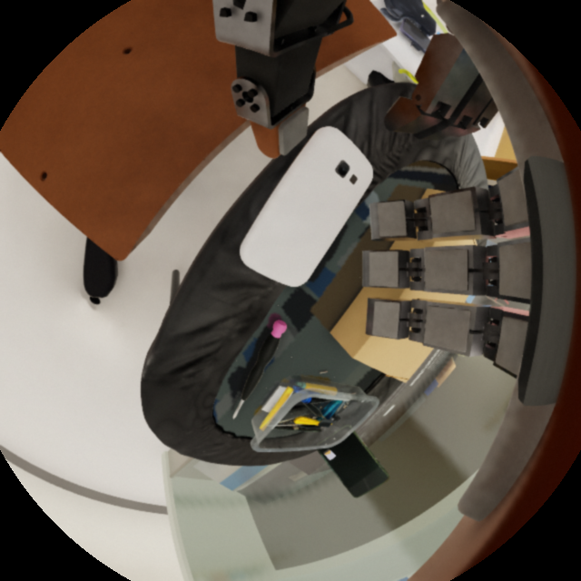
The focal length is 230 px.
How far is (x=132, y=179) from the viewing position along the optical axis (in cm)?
18.8

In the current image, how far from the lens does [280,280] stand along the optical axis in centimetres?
17.5

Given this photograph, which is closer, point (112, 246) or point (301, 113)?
point (301, 113)

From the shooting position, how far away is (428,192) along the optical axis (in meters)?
0.201

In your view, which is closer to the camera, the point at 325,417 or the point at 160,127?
the point at 160,127

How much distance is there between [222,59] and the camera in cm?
15.7

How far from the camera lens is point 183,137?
0.191 meters

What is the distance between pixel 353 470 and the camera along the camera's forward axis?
31.5 centimetres

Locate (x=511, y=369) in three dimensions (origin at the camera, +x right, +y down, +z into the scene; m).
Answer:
(0.108, 0.039, 0.069)

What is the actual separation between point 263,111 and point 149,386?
23.2 cm

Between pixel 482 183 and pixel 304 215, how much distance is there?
323 millimetres

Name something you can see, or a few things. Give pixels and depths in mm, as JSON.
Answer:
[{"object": "small screwdriver", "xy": [270, 345], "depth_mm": 199}, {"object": "white back cover", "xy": [310, 200], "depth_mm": 153}, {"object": "clear plastic tool tray", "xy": [270, 408], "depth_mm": 232}, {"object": "black phone", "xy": [352, 471], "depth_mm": 314}]

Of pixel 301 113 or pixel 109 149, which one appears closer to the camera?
pixel 301 113

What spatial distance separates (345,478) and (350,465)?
32mm

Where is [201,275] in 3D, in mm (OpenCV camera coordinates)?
(-65, -11, 156)

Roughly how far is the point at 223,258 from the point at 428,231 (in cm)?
15.0

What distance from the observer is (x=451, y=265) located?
0.119 metres

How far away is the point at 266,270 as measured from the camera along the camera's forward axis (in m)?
0.165
